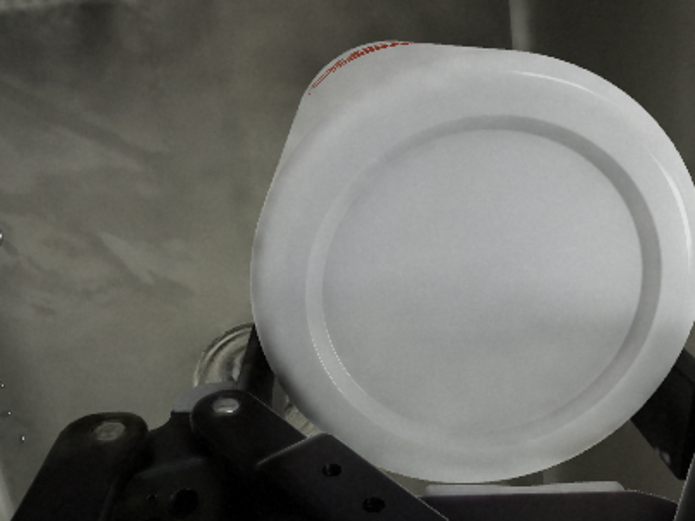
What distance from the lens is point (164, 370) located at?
613 millimetres

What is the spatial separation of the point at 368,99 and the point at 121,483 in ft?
0.241

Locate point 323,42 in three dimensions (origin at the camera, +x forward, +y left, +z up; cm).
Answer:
(51.9, 2.0, 17.9)

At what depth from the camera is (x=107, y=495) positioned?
0.095 meters

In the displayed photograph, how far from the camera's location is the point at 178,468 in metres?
0.109

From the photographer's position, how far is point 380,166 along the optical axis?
11.6cm

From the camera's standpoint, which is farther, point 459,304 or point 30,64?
point 30,64

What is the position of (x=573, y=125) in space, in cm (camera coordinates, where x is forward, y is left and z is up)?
(11.3, -4.0, 2.4)

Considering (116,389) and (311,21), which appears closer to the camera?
(311,21)

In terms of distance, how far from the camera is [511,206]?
0.120m

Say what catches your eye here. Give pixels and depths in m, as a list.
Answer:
- white water bottle [407, 206]: 0.119 m

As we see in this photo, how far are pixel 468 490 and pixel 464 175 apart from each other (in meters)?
0.054

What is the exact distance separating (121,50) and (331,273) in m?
0.463

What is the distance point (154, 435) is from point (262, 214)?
0.043 metres

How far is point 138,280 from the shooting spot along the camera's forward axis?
0.583 metres

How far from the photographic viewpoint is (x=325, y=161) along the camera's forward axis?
11.4 cm

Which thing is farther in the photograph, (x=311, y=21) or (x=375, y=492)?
(x=311, y=21)

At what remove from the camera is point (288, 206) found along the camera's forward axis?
117mm
